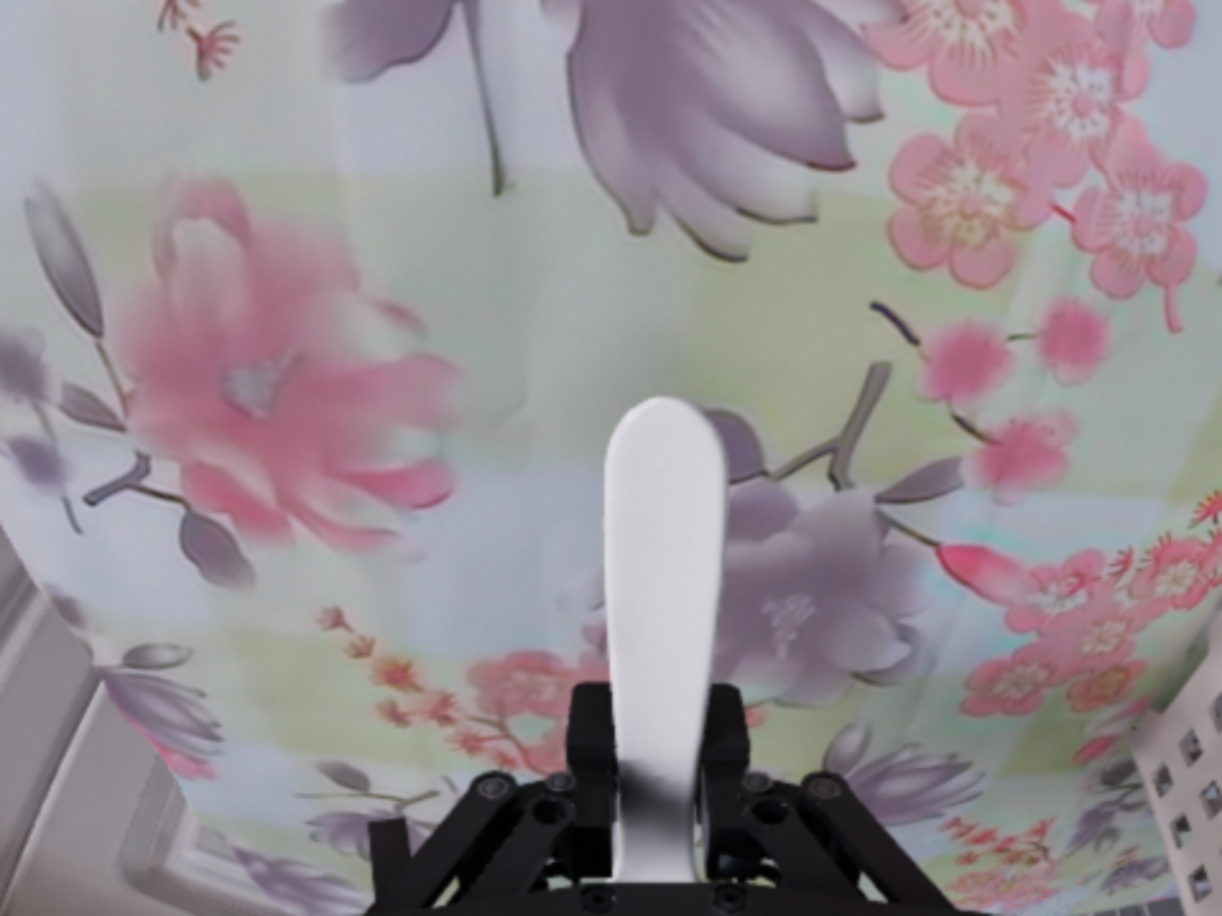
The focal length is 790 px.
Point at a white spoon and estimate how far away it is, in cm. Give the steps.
Location: (659, 636)
Opposite edges: (607, 640), (716, 640)
Apparent span = 716 - 607 = 109 px
Actual span ≈ 1.6 cm
Depth = focal length * actual span / apparent span = 790 * 1.6 / 109 = 11.6 cm
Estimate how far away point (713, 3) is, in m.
0.100
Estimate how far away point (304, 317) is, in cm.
13.4
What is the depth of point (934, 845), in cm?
26.8
